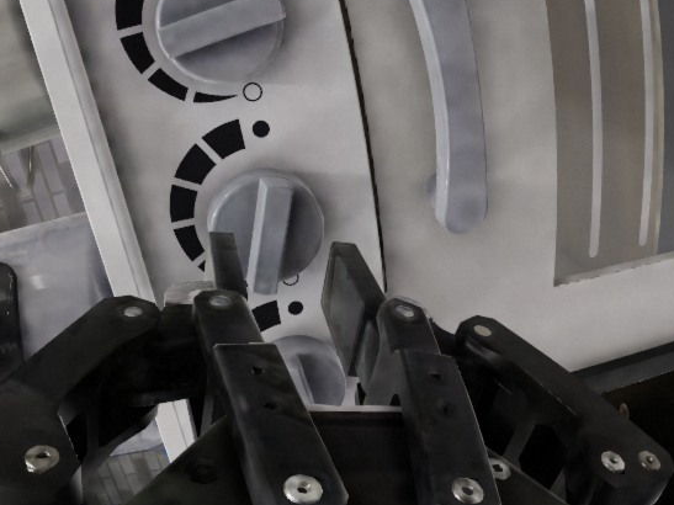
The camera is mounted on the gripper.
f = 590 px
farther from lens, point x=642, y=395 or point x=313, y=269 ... Point x=642, y=395.
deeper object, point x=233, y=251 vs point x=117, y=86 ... Point x=117, y=86.
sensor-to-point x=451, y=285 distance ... 24.7cm.
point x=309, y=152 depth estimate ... 20.9cm.
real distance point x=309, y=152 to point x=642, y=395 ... 54.7cm.
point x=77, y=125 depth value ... 17.3cm.
